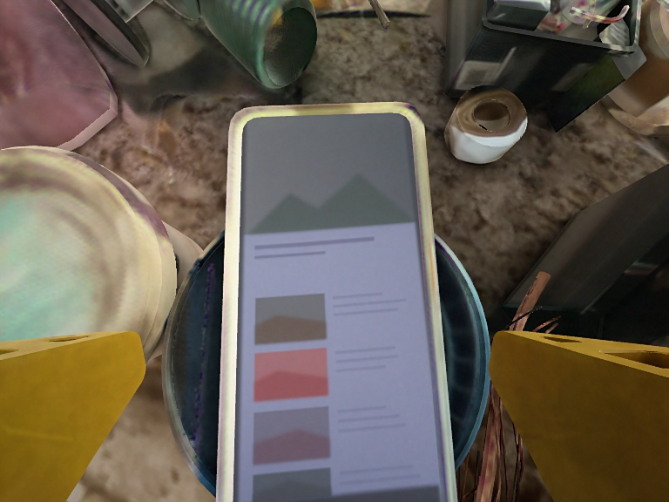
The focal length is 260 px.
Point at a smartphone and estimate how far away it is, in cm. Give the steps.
Location: (318, 268)
Edge pixels: (223, 301), (439, 301)
Apparent size = 439 - 223 = 216 px
True size ~ 7.9 cm
Depth = focal length * true size / apparent size = 260 * 7.9 / 216 = 9.5 cm
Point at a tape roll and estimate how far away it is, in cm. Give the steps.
Location: (478, 150)
Edge pixels: (459, 99), (508, 149)
Apparent size = sqrt((508 - 459)**2 + (149 - 99)**2) = 70 px
True size ~ 5.2 cm
Depth = focal length * true size / apparent size = 260 * 5.2 / 70 = 19.3 cm
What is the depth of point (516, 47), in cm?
18.0
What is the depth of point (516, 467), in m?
0.12
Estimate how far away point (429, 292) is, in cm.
9.7
